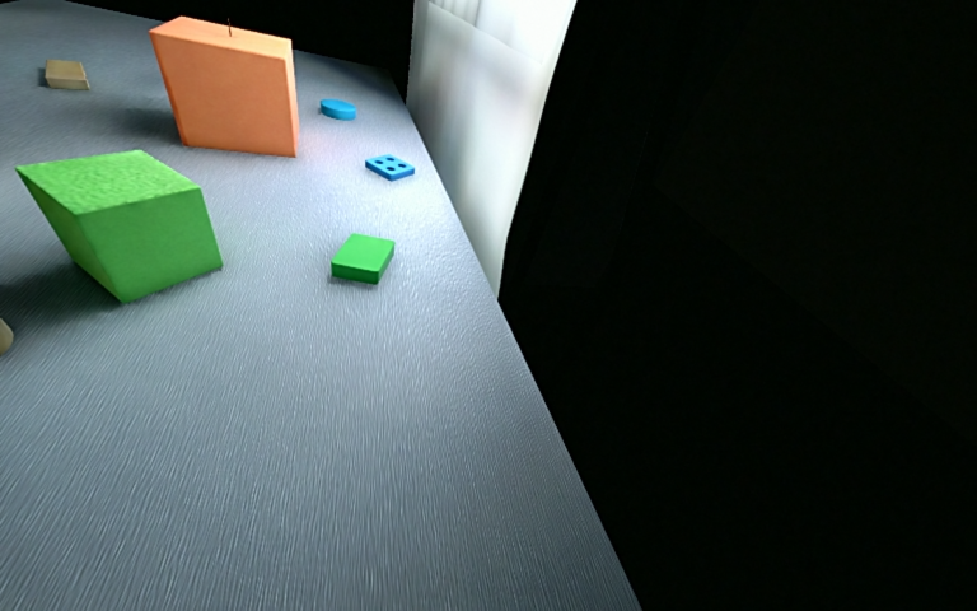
true width of the green block at x=365, y=255 = 4.1 centimetres
the green block at x=365, y=255 depth (from camera) = 28.1 centimetres
camera-nearest of the green textured block at x=135, y=257 and the blue round disc at x=342, y=112 = the green textured block
3D dist the small tan rectangular block at x=54, y=75 to the green textured block at x=135, y=257 = 39.2 centimetres
